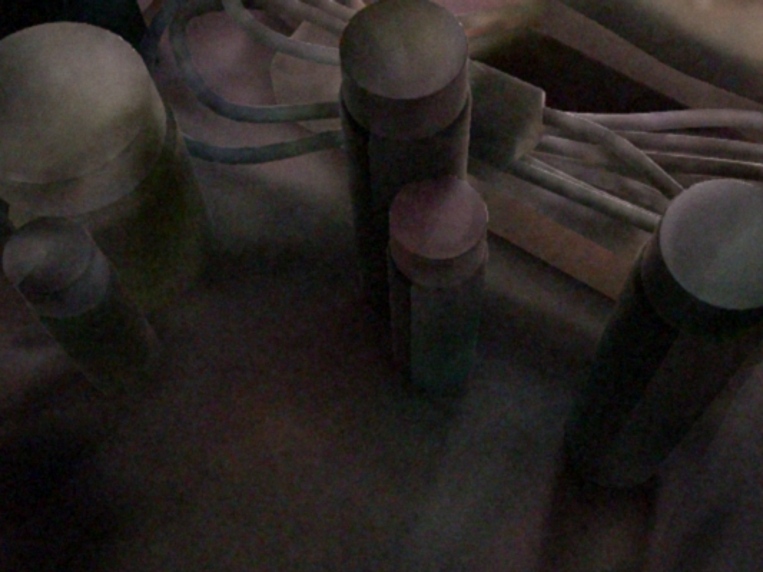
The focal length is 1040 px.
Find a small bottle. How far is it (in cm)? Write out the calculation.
Location: (106, 346)
Endpoints: (47, 331), (122, 280)
Span in pixels = sqrt((122 - 47)^2 + (331 - 280)^2) = 91 px
Real span: about 2.5 cm
Distance from the camera = focal length * real span / span in pixels = 1040 * 2.5 / 91 = 28.6 cm
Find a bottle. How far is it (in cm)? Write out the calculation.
Location: (660, 394)
Endpoints: (598, 344), (707, 407)
Span in pixels = sqrt((707 - 598)^2 + (407 - 344)^2) = 126 px
Real span: about 3.1 cm
Distance from the camera = focal length * real span / span in pixels = 1040 * 3.1 / 126 = 25.6 cm
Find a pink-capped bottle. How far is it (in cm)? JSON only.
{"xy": [445, 247], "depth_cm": 26.3}
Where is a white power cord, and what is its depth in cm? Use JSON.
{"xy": [507, 124], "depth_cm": 32.6}
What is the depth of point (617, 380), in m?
0.264
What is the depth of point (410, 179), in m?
0.269
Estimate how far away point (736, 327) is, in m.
0.216
